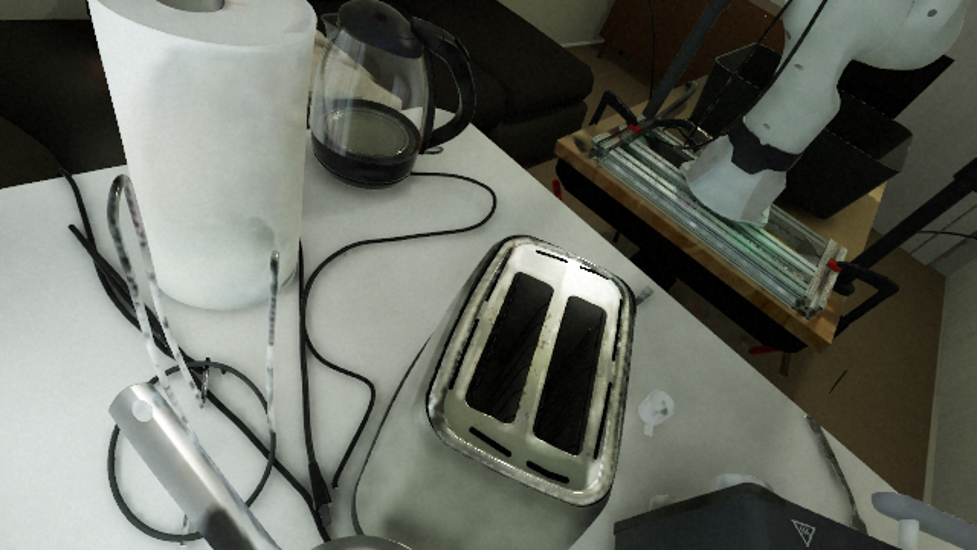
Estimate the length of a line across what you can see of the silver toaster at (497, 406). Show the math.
Actual size ≈ 17.5 cm
Edges: (407, 370), (619, 455)
Apparent size = √((619 - 407)² + (455 - 370)²) = 228 px
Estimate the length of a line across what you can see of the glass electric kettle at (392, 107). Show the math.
Actual size ≈ 20.7 cm
Edges: (383, 183), (403, 17)
Apparent size = √((403 - 383)² + (183 - 17)²) = 167 px
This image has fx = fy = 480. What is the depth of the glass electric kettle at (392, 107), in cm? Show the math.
Depth = focal length × actual size / apparent size = 480 × 20.7 / 167 = 59.5 cm
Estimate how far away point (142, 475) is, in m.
0.383
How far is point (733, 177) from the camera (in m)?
0.833
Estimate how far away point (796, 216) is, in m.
1.089
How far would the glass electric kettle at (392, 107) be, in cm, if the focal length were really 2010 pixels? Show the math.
Depth = focal length × actual size / apparent size = 2010 × 20.7 / 167 = 249.1 cm
